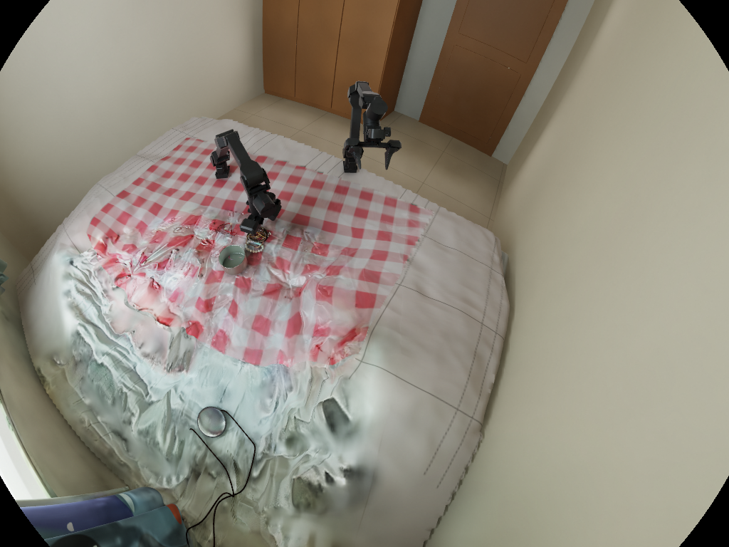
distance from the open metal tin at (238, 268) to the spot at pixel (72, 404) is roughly 0.802 m
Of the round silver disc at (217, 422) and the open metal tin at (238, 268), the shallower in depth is the round silver disc.
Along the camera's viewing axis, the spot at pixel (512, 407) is 0.635 m out.
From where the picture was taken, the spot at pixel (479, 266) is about 1.060 m away.
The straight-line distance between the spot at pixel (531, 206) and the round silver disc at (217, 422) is 1.653 m.
